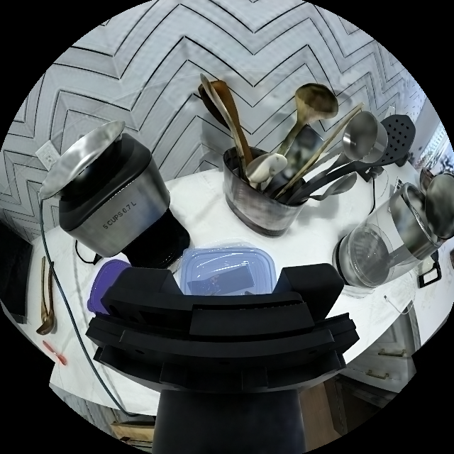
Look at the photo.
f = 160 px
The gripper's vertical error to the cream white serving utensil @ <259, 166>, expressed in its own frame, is 10.4 centimeters up.
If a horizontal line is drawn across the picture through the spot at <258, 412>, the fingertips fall above it.
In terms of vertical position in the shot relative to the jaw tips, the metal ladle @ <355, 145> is further up.
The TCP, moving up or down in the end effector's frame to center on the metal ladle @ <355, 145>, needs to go 15.7 centimeters up.
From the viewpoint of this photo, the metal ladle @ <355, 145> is 15.6 centimeters away.
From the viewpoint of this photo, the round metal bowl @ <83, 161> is 16.5 centimeters away.
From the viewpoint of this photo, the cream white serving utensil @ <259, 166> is 25.2 centimeters away.
